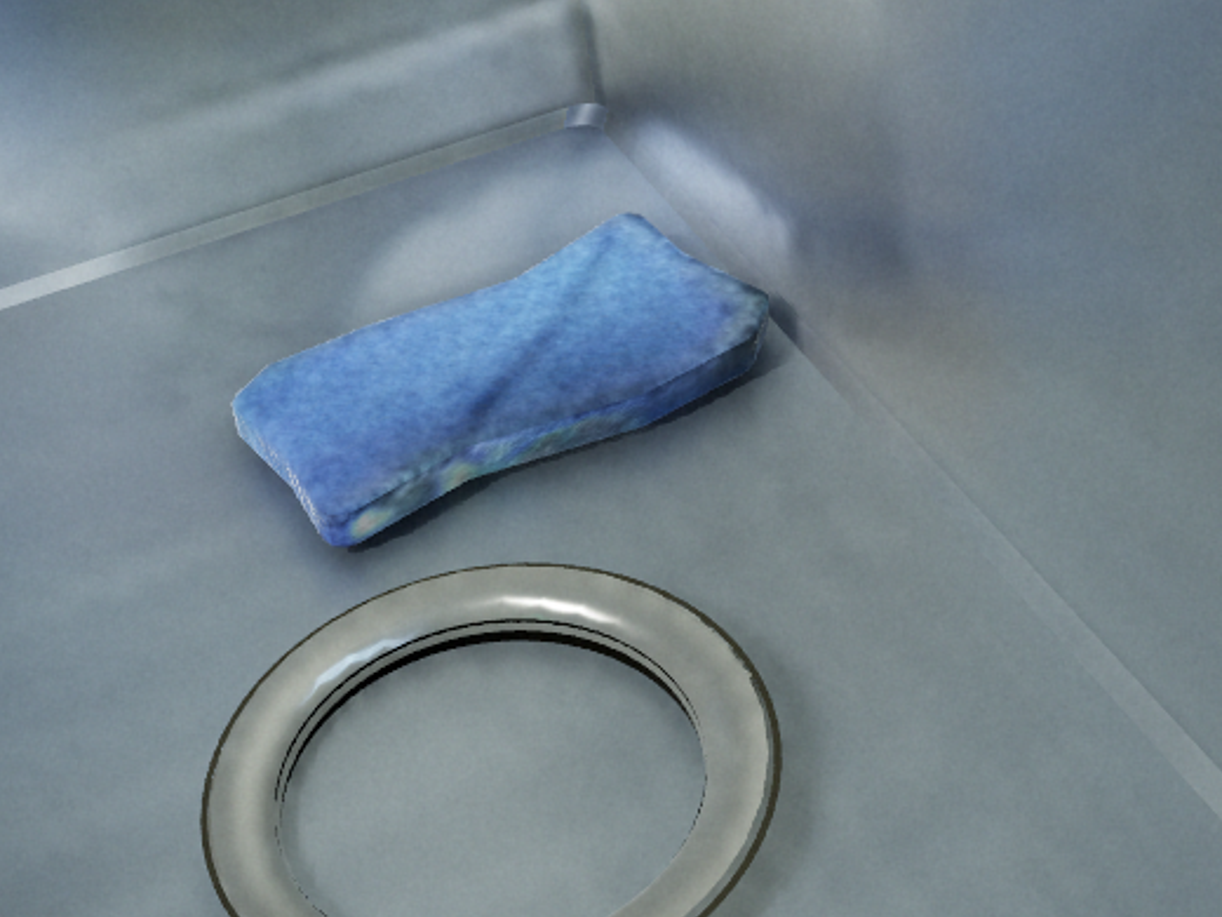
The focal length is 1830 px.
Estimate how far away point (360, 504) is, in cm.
43.2
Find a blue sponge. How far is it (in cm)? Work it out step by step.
Position in the image: (532, 332)
Opposite edges: (276, 472), (733, 275)
Span in pixels = √((733 - 276)² + (472 - 275)²) = 498 px
True span ≈ 13.0 cm
Distance from the camera = focal length × true span / span in pixels = 1830 × 13.0 / 498 = 47.8 cm
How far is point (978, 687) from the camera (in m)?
0.37
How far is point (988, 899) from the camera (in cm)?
32.7
